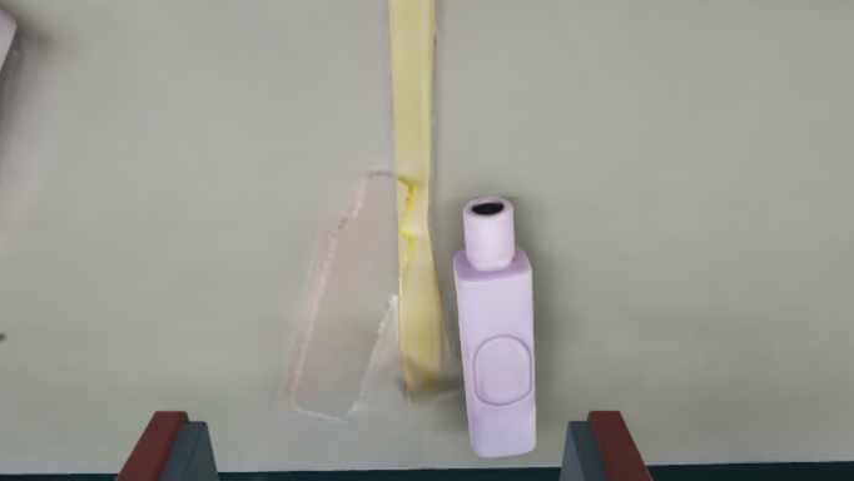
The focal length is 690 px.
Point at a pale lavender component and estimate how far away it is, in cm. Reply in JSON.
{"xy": [490, 327], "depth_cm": 12.8}
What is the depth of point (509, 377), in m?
0.13
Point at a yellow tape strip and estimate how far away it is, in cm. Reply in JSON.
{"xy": [422, 371], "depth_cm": 15.0}
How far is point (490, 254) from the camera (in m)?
0.12
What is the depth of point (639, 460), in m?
0.09
